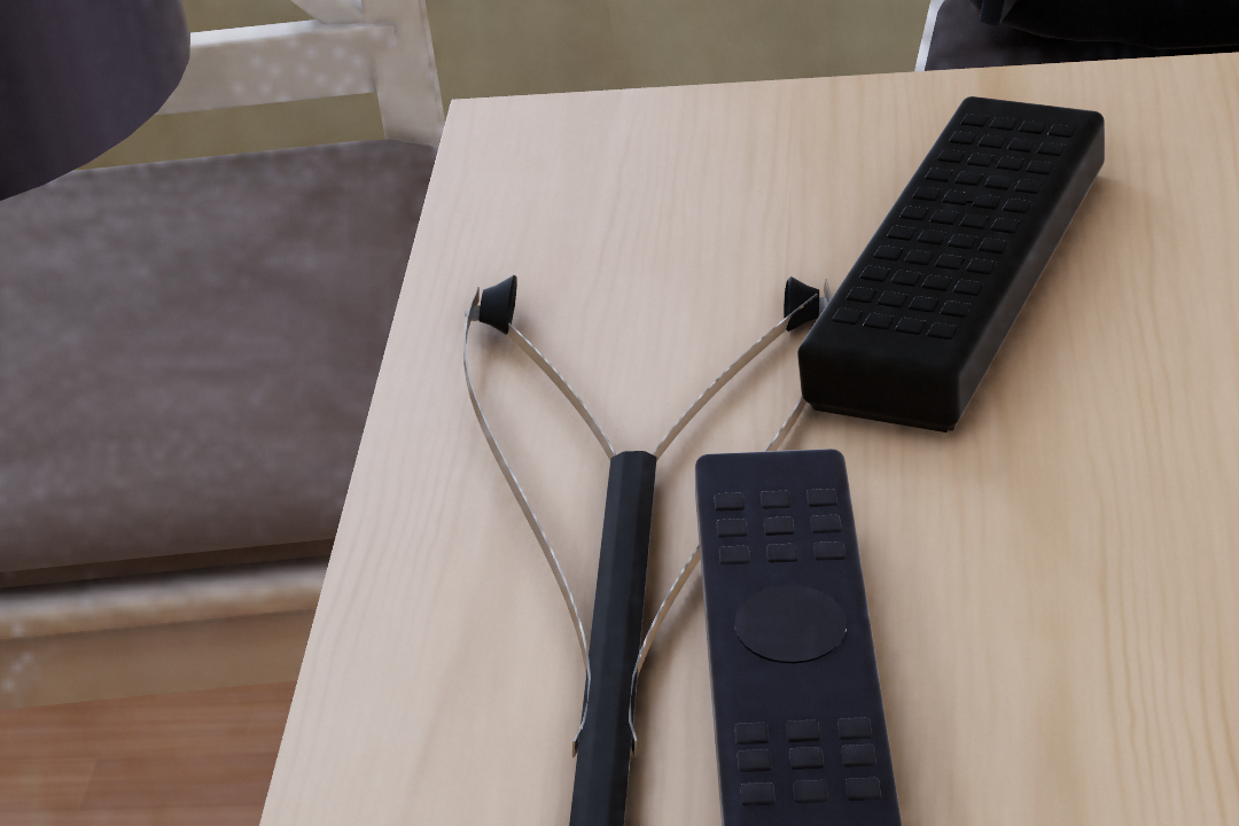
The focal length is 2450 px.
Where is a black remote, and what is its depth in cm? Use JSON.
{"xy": [893, 336], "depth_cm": 77.8}
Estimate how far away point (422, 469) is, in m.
0.791
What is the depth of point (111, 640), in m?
1.250
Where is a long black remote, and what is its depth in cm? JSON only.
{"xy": [791, 628], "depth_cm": 67.5}
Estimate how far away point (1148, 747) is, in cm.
66.5
